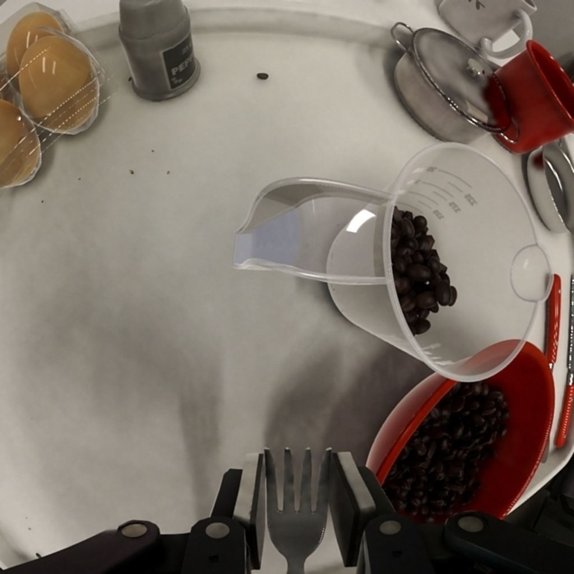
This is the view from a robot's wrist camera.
The camera's distance to the grey shaker at pixel <158, 75> comes out to 4.8 in.
The depth of the clear measuring cup at pixel <473, 287> is 5.0 in.
The small steel pot at pixel <445, 127> appears at a camera distance of 6.3 in.
The 3D distance between the spot at <65, 216> and the spot at <361, 356> comes to 7.6 in.
From the viewpoint of this photo, the spot at <41, 255> is 5.0 in away.
Looking through the camera, the spot at <9, 249> is about 4.8 in away.
The spot at <361, 356> appears at a camera distance of 6.4 in.
In this image, the depth of the spot at <111, 255> is roughly 5.4 in.
